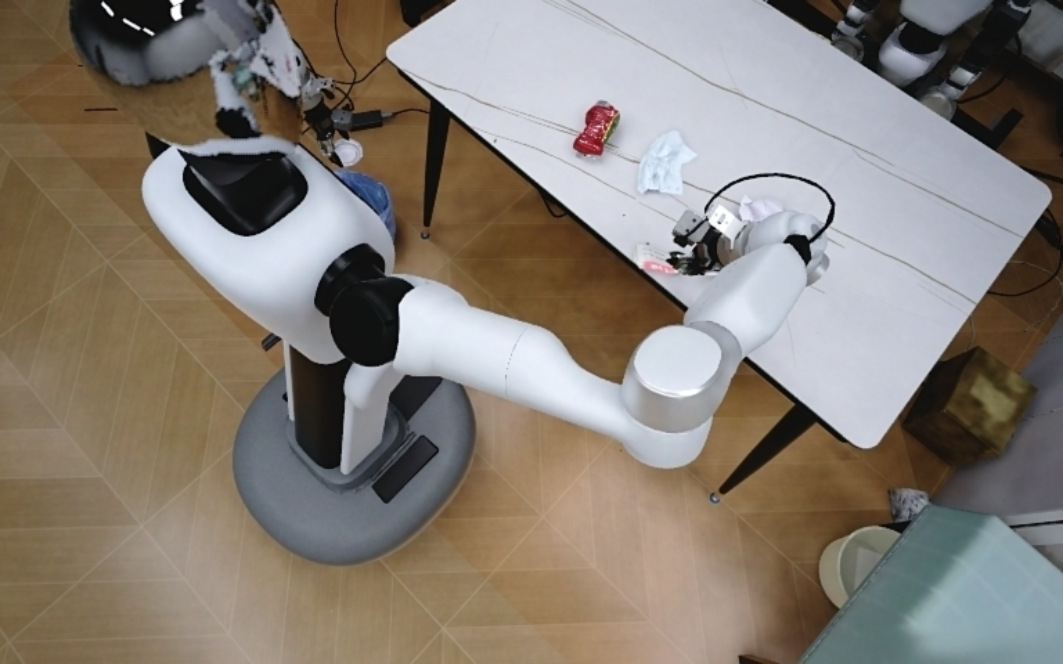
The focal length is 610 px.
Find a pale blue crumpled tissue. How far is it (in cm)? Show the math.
Location: (669, 179)
Opposite edges: (643, 156), (680, 170)
Size in the image = √((680 − 643)² + (170 − 156)²) = 40 px
Real size ≈ 8.3 cm
Distance = focal length × real size ÷ size in the image = 610 × 8.3 ÷ 40 = 126.6 cm
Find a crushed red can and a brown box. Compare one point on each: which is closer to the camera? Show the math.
Crushed red can: pixel (586, 144), depth ≈ 123.9 cm
Brown box: pixel (955, 392), depth ≈ 170.7 cm
Compare the depths: 123.9 < 170.7
Closer to the camera: crushed red can
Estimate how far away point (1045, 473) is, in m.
1.429
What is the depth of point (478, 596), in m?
1.643
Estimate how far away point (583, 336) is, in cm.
194.0
